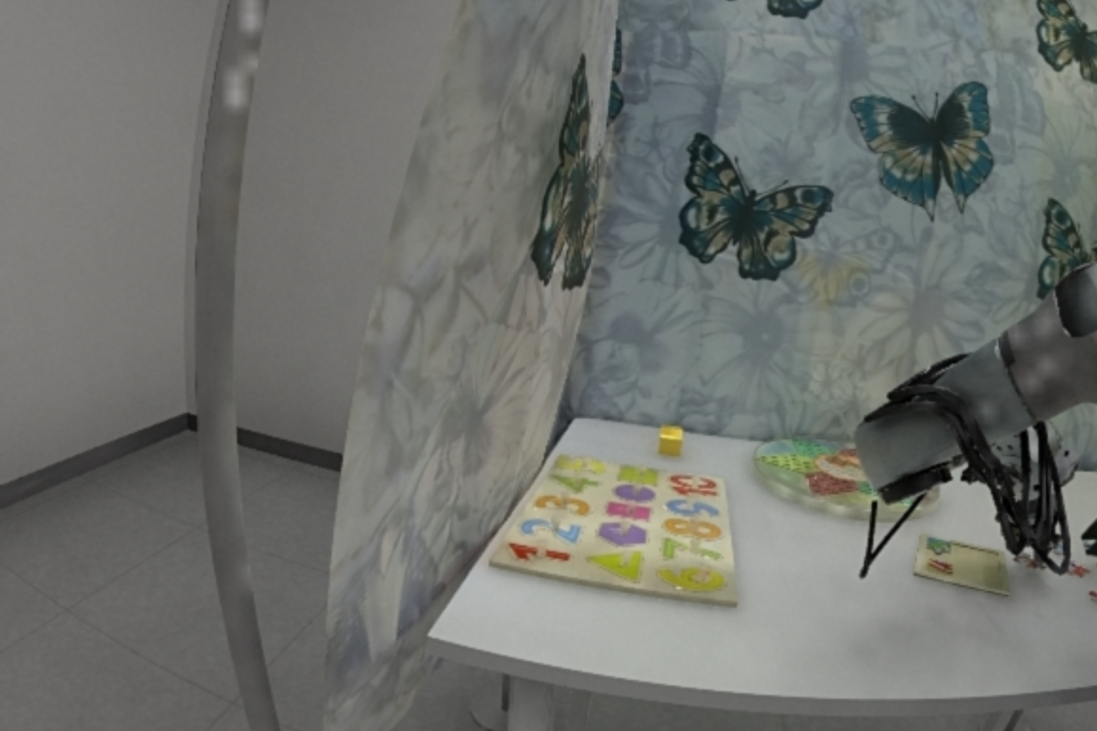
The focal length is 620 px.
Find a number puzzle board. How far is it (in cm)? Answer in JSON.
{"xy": [592, 519], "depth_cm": 59.6}
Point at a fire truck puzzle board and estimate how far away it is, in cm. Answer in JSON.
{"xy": [988, 572], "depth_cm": 54.1}
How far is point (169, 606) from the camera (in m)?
1.235
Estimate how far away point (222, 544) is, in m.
0.282
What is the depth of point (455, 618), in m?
0.432
